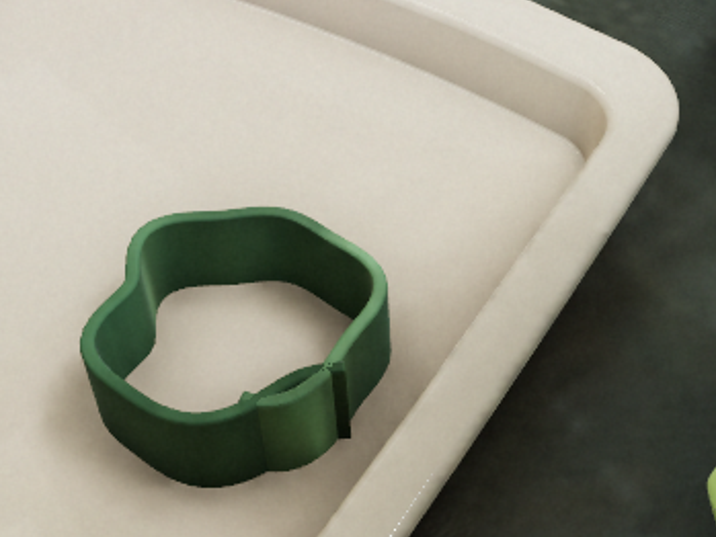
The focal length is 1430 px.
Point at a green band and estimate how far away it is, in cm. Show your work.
Pixel: (236, 253)
Edges: (166, 477), (306, 215)
Span in pixels = √((306 - 166)² + (477 - 215)²) = 297 px
Real span ≈ 4.5 cm
Depth = focal length · real span / span in pixels = 1430 · 4.5 / 297 = 21.7 cm
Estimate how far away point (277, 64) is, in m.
0.266
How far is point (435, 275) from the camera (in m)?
0.234
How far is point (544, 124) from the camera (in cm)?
25.8
